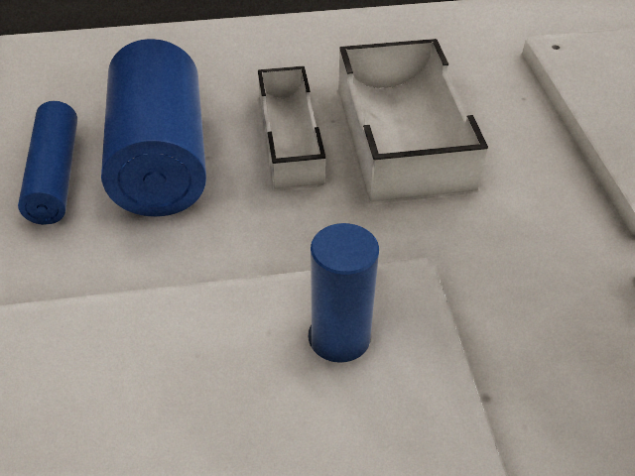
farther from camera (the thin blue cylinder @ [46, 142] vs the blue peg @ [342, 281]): The thin blue cylinder.
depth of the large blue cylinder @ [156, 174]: 0.227m.
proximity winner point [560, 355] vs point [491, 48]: Point [560, 355].
